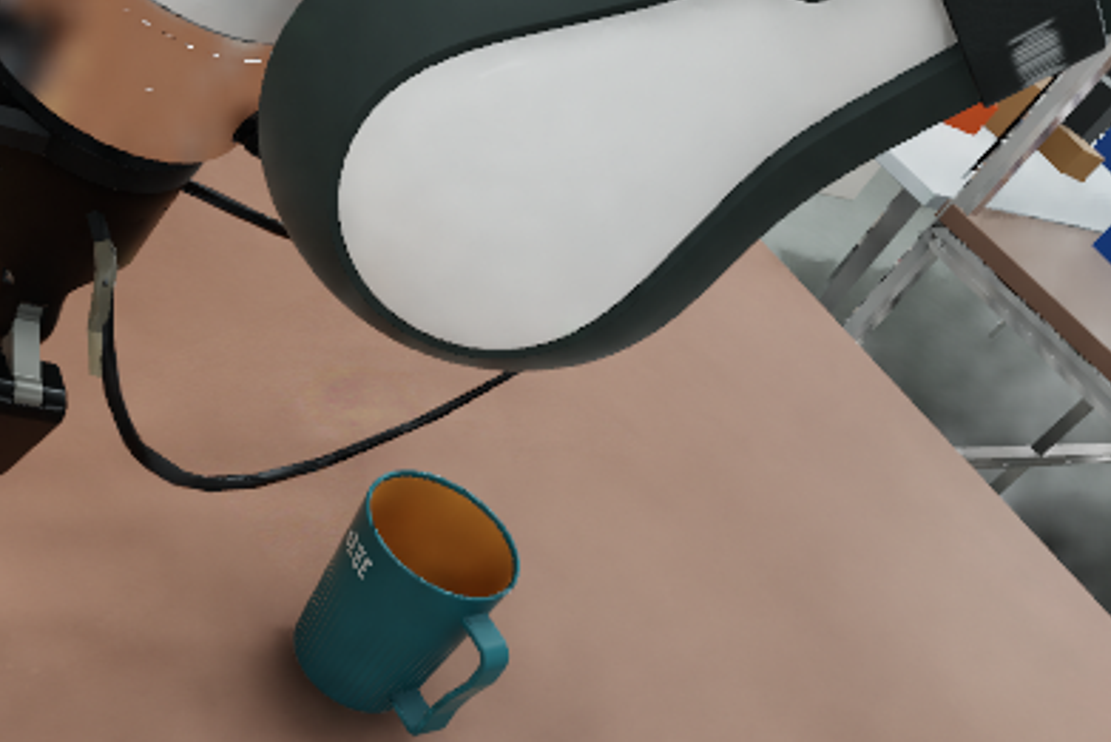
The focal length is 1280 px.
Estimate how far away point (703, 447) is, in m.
0.989
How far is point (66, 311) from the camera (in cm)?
73.8
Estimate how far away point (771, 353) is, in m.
1.179
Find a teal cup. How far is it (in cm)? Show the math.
Position in the image: (362, 646)
Opposite edges: (363, 713), (480, 499)
Span in the image = sqrt((480 - 363)^2 + (713 - 499)^2) = 244 px
True span: about 11.8 cm
Distance from the camera = focal length * true span / span in the image = 1280 * 11.8 / 244 = 61.9 cm
